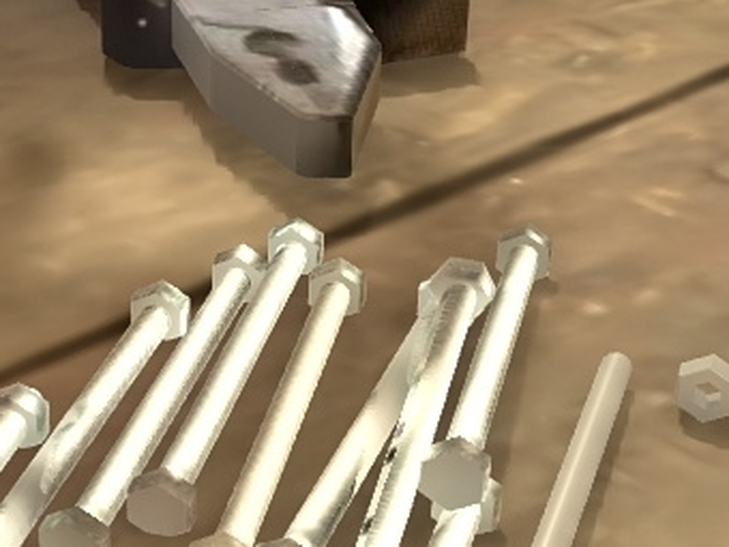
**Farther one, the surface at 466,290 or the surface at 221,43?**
the surface at 221,43

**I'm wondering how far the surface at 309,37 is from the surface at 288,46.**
6 mm

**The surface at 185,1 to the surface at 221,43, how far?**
24 mm

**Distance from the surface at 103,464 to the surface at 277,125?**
100 mm

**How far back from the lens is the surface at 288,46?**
357 mm

